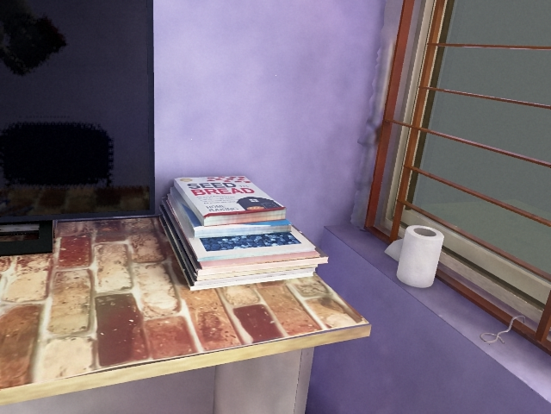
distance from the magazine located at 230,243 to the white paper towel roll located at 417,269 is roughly three hundred sixty-nine millimetres
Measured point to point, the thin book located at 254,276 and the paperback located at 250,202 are one hundred fifty-eight millimetres apart.
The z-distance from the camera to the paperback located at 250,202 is seven hundred eighty-two millimetres.
